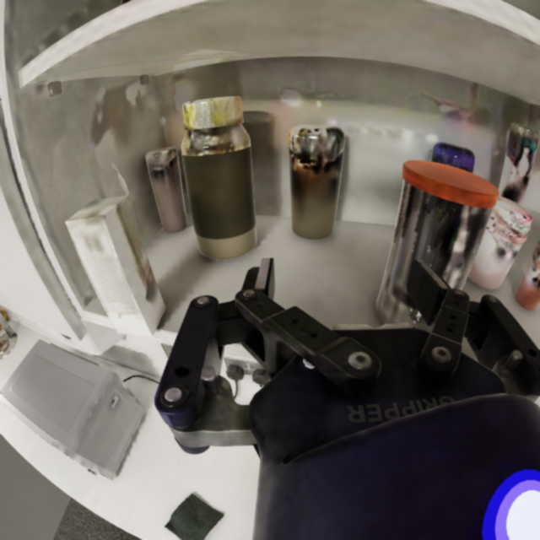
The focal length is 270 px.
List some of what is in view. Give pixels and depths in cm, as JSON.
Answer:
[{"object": "dark cloth", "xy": [191, 522], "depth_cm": 47.5}, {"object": "small cylindrical container", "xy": [173, 219], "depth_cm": 36.6}, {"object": "grey microwave", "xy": [76, 410], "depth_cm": 52.7}, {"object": "orange canister lid", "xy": [473, 186], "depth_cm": 13.4}, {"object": "tapered container", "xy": [320, 144], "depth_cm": 26.8}, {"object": "clear whitish container", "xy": [99, 196], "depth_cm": 14.5}]

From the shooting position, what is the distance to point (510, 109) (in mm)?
223

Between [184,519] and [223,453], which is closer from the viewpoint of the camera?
[184,519]

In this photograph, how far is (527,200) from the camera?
0.255m

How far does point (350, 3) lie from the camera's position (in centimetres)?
9.1

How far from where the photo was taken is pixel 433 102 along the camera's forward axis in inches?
10.27

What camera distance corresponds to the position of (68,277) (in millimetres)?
226

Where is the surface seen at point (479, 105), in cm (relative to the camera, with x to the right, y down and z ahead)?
(28.7, -22.6, 23.9)

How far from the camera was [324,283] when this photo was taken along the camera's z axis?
0.275 m

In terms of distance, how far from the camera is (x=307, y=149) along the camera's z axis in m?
0.275

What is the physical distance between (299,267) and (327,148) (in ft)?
0.453

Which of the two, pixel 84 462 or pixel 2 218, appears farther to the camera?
pixel 84 462

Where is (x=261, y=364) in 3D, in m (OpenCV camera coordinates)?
(-0.003, 0.039, 0.106)

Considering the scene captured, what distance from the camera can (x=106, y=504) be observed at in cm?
49.1

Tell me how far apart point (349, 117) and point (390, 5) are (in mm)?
232

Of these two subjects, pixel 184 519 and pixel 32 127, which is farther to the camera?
pixel 184 519

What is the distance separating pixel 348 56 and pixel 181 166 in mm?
292

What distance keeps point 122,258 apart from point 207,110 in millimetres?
158
